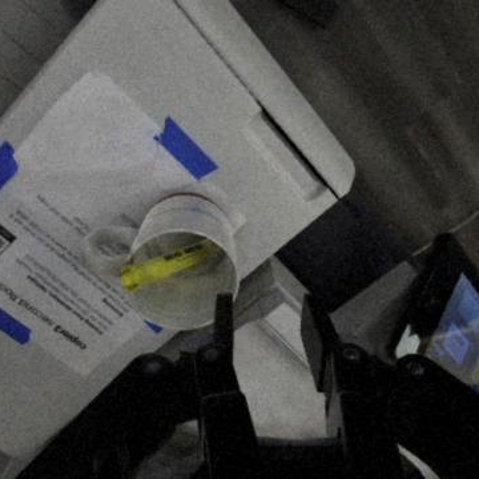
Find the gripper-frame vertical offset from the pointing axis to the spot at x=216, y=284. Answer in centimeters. 7.0 down
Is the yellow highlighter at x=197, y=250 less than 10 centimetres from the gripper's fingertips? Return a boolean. False
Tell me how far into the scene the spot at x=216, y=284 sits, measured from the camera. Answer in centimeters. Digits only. 33.4
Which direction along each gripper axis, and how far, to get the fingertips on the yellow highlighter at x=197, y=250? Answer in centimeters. 4.4 to the left, then 4.2 down, then 15.9 forward
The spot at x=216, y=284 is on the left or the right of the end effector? left
